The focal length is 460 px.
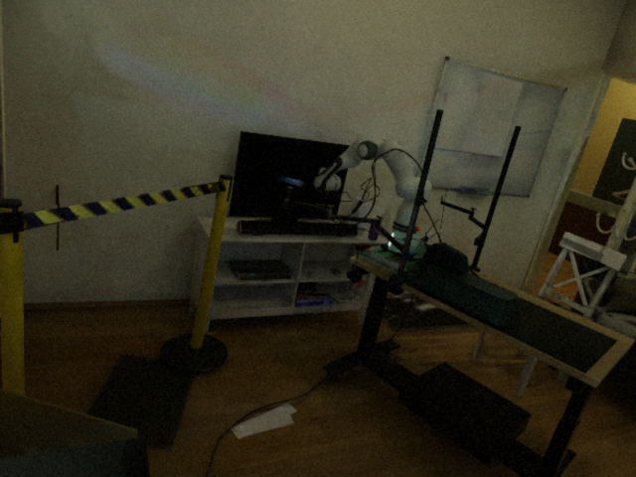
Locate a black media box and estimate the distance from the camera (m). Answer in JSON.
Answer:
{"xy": [260, 265], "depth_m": 2.915}

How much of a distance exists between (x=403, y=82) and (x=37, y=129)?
88.98 inches

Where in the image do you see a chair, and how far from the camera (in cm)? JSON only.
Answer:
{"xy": [607, 259], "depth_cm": 284.7}

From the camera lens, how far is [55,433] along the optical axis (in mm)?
1240

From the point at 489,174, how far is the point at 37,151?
320.7 centimetres

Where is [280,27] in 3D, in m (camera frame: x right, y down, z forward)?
(-0.220, -1.247, 2.695)

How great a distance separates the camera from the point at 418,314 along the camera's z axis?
3.650 meters

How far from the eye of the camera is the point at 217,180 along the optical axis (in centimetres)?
288.0

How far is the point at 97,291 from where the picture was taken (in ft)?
9.304

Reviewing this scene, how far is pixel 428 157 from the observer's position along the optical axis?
1984 mm

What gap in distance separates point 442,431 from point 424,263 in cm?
80.9

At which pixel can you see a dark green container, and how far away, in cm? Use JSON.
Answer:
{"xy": [493, 310], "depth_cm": 184.3}

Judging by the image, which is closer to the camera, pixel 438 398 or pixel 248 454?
pixel 248 454

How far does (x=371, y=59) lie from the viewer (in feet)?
9.829

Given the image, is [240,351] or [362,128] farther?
[362,128]

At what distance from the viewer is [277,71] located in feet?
9.126

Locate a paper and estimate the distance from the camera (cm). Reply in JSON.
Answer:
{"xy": [239, 428], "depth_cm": 211.8}

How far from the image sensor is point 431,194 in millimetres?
3618

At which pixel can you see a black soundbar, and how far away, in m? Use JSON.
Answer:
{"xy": [327, 227], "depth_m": 2.908}

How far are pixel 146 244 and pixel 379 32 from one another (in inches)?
79.16

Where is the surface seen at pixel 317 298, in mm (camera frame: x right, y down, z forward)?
(-3, 403, 3061)

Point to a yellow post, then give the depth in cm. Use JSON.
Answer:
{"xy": [200, 359], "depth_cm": 248.1}

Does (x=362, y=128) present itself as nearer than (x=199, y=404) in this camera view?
No
